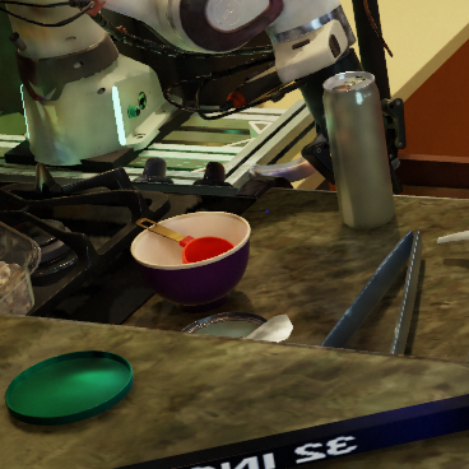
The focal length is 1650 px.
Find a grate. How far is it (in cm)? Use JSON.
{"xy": [40, 190], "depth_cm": 175.0}
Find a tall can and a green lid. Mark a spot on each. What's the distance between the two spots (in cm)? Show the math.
Tall can: at (362, 145), depth ~ 165.1 cm
Green lid: at (107, 380), depth ~ 112.3 cm
Gap across the image ~ 22.0 cm
Depth gap = 165.1 - 112.3 = 52.8 cm
Distance = sqrt(gap across the image**2 + depth gap**2) = sqrt(22.0**2 + 52.8**2) = 57.2 cm
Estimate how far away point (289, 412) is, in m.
1.064
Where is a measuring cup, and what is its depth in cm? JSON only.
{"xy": [193, 246], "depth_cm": 157.1}
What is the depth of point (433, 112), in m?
3.529
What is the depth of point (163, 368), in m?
1.133
